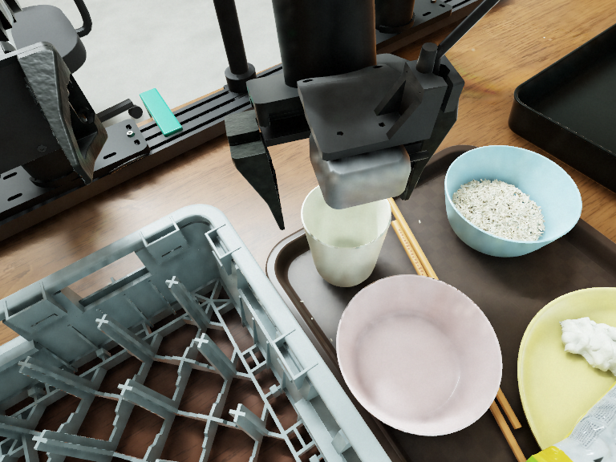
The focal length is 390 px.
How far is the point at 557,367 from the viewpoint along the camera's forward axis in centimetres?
31.7

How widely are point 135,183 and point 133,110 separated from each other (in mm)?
1395

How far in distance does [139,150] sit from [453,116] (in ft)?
1.207

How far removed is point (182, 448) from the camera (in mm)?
310

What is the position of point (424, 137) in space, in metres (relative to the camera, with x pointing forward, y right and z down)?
(0.176, 0.053, -0.043)

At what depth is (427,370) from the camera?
1.059 ft

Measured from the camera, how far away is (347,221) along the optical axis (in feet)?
1.248

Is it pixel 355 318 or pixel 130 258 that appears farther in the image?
pixel 130 258

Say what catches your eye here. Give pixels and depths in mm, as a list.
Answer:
- pale pink bowl (417, 363): 326 mm
- light blue bowl (565, 204): 370 mm
- grey dishwasher rack (135, 303): 339 mm

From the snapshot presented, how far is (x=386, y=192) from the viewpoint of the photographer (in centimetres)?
18.5

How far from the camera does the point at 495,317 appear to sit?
35.0 centimetres

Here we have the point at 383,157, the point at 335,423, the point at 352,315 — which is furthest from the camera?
the point at 352,315

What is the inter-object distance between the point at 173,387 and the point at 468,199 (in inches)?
13.26

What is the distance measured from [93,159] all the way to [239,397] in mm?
222

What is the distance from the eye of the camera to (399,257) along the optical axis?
15.43 inches

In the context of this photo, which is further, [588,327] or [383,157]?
[588,327]

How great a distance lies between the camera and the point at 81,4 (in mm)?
1262

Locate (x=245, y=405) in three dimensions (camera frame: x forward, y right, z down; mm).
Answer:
(325, -53, 148)
